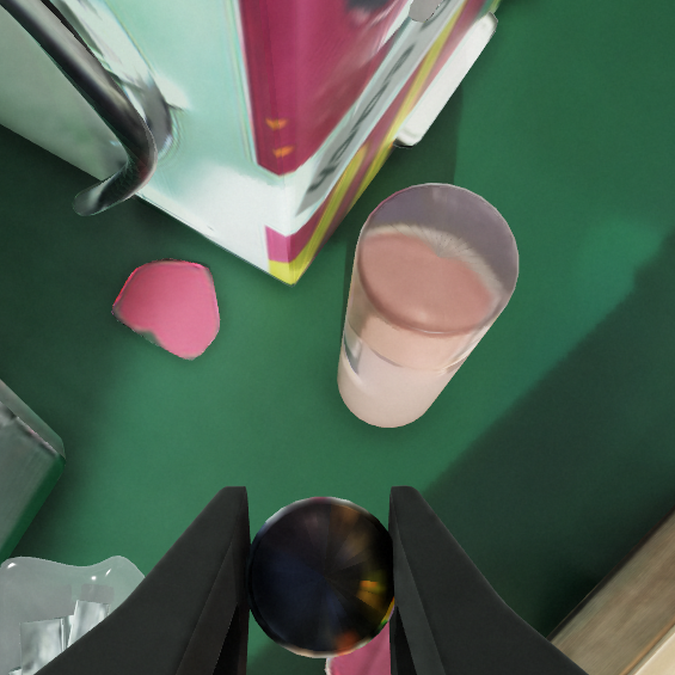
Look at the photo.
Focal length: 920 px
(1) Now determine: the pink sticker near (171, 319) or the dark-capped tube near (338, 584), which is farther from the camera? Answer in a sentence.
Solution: Between the pink sticker near (171, 319) and the dark-capped tube near (338, 584), the object deeper in the scene is the pink sticker.
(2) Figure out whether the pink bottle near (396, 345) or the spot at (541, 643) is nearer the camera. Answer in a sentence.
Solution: Between the spot at (541, 643) and the pink bottle near (396, 345), the one more in the foreground is the spot at (541, 643).
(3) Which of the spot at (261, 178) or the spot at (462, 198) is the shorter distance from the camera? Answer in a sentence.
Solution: Of the two, the spot at (261, 178) and the spot at (462, 198), the one nearest the camera is the spot at (462, 198).
